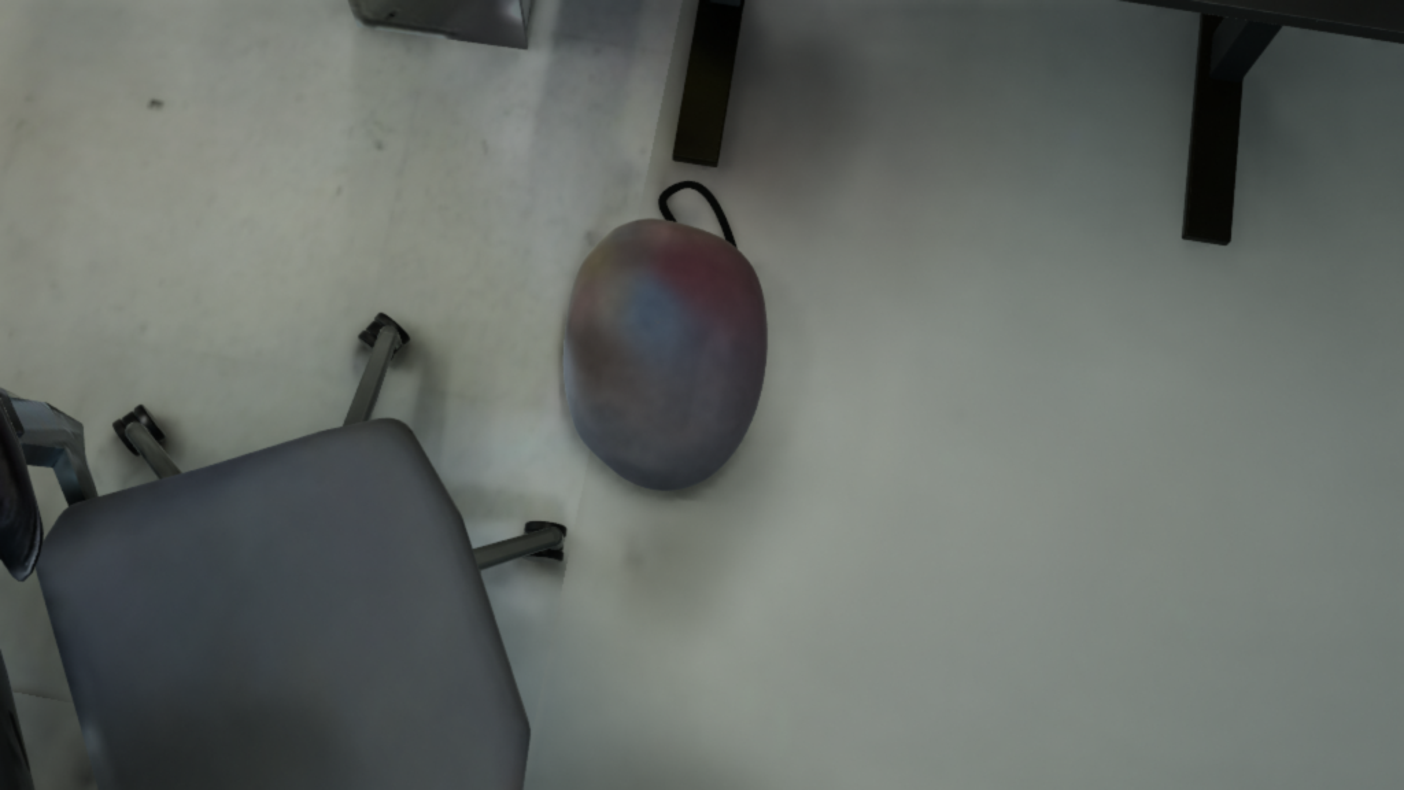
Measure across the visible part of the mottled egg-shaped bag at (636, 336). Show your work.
Real size ≈ 29.6 cm
Endpoints: (564, 336), (767, 336)
Size in the image = 767 - 564 = 203 px
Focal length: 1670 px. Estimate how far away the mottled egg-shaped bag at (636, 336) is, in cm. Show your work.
Depth = focal length * real size / size in the image = 1670 * 29.6 / 203 = 243.5 cm
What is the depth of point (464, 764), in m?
1.989
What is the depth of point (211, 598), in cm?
203.4
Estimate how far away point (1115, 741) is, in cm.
240.9
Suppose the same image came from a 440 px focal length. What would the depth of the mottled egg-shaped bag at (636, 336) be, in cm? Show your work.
Depth = focal length * real size / size in the image = 440 * 29.6 / 203 = 64.2 cm
